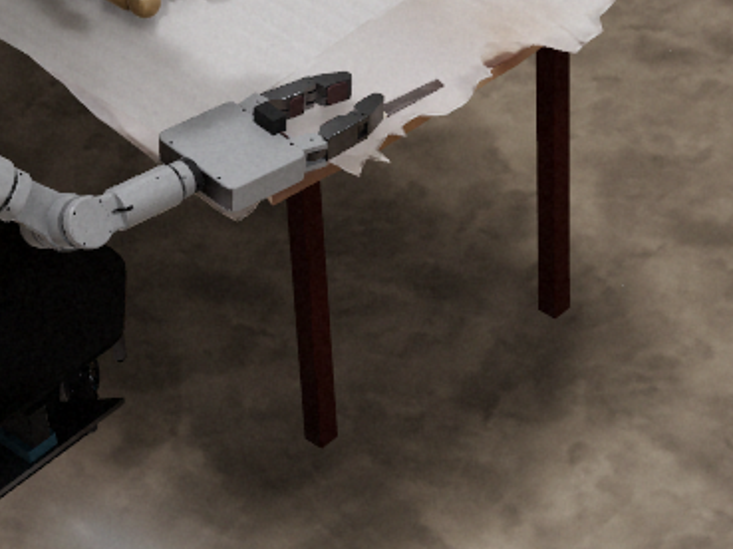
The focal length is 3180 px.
> Depth of pixel (147, 28) from the viewer? No need to be exact.
Depth: 4.4 metres.
> Looking at this photo, what's the depth of pixel (100, 239)? No need to be exact.
It's 3.9 metres away.
> How much distance lies between pixel (24, 14) and pixel (147, 28), point to point? No need to be exact.
Just about 0.2 metres.
> How far from the camera would you say pixel (24, 14) is? No need to be exact.
Around 4.4 metres.
> Measure pixel (247, 30) to pixel (100, 239), straight line. No need to be exact.
My estimate is 0.5 metres.
> need distance pixel (22, 418) to pixel (132, 34)
No need to be exact.
The distance is about 0.6 metres.
> 1.9 metres — is pixel (100, 309) closer than that to the camera? True or false?
false
